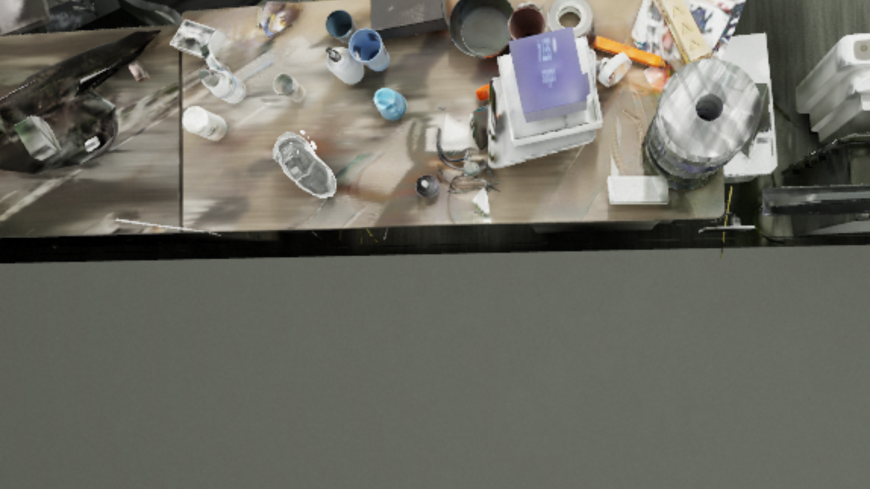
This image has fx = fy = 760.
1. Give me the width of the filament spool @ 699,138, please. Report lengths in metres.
About 0.21 metres
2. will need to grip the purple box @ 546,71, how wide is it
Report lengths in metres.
About 0.15 metres
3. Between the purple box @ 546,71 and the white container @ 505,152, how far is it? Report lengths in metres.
About 0.26 metres
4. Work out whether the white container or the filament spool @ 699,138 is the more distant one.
The white container
